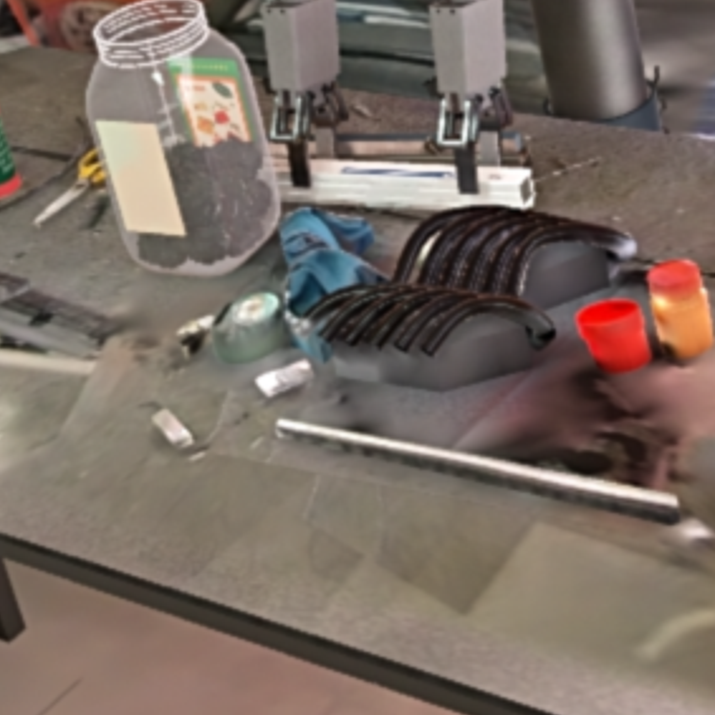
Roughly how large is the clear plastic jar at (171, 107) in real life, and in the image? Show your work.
Actual span ≈ 30.8 cm
Endpoints: (144, 0), (213, 275)
Span in pixels = √((213 - 144)² + (275 - 0)²) = 284 px
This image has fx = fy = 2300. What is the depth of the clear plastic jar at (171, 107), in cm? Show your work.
Distance from the camera = focal length · actual span / span in pixels = 2300 · 30.8 / 284 = 249.4 cm
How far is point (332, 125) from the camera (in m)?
2.614
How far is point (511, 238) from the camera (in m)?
2.284
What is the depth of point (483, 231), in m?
2.319
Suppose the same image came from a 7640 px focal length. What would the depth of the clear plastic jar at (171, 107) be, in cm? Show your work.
Distance from the camera = focal length · actual span / span in pixels = 7640 · 30.8 / 284 = 828.6 cm
